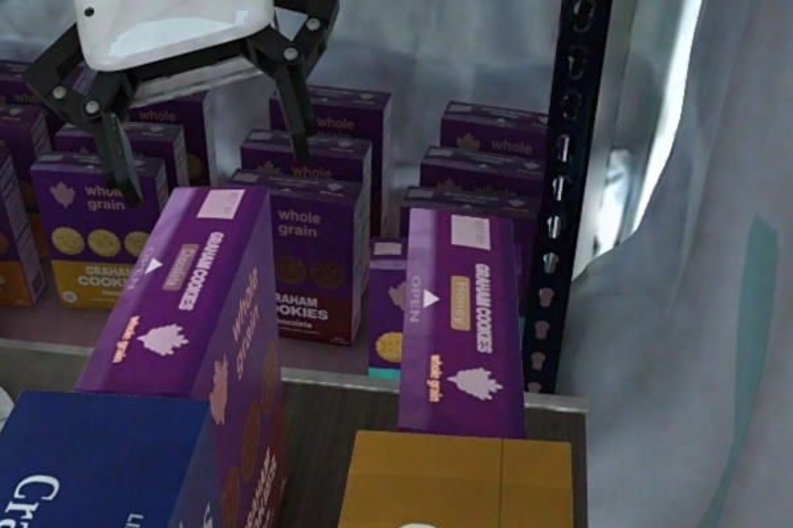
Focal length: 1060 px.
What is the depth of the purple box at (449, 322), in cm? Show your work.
True size ≈ 4.6 cm
Endpoints: (403, 320), (519, 327)
Size in the image = sqrt((519 - 403)^2 + (327 - 320)^2) = 116 px
Depth = focal length * true size / size in the image = 1060 * 4.6 / 116 = 42.0 cm
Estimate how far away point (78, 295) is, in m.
1.240
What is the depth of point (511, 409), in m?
0.383
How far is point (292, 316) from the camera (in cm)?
116.8
